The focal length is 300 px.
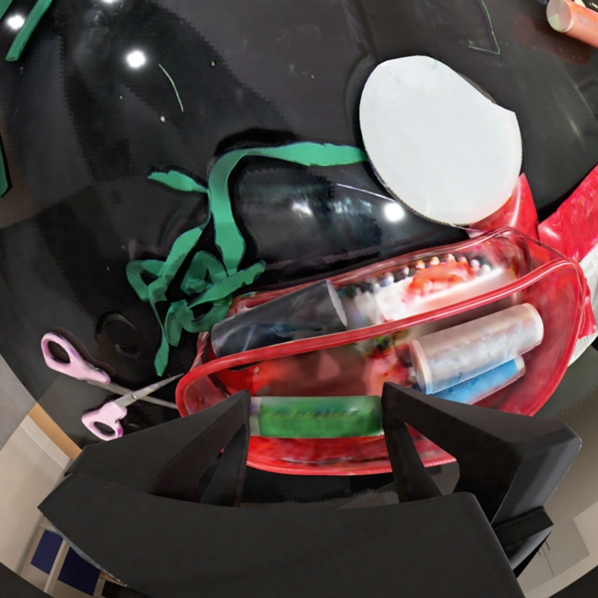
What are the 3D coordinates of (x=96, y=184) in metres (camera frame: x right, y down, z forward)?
(-0.083, -0.047, 0.098)

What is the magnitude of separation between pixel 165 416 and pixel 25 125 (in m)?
0.173

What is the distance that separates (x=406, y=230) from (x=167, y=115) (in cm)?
10.0

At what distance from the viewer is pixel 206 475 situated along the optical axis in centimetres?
17.9

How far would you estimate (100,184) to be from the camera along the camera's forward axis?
98mm

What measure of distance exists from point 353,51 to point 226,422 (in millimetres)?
127

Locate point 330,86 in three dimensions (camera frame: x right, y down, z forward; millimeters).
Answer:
(11, -73, 86)

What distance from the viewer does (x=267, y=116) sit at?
90 mm

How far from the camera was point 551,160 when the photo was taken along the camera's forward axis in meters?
0.091

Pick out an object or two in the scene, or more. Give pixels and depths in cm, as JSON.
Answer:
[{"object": "dark grey thread spool", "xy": [314, 308], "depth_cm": 9.4}, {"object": "white round disc", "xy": [471, 161], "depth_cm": 8.9}, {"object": "white thread spool", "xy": [497, 333], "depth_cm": 9.6}, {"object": "green thread spool", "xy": [283, 419], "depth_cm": 10.9}, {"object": "pink handled scissors", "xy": [110, 411], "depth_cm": 14.4}, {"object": "tangled green fabric strip", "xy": [176, 319], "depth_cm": 12.2}]

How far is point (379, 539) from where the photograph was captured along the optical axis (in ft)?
0.098

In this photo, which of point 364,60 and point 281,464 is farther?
point 281,464

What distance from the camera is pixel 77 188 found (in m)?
0.098

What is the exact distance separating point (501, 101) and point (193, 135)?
122 millimetres

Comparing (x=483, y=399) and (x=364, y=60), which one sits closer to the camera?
(x=364, y=60)

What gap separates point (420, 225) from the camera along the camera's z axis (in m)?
0.107

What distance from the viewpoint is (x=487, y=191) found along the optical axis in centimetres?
9.3

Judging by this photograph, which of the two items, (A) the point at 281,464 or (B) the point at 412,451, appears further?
(A) the point at 281,464
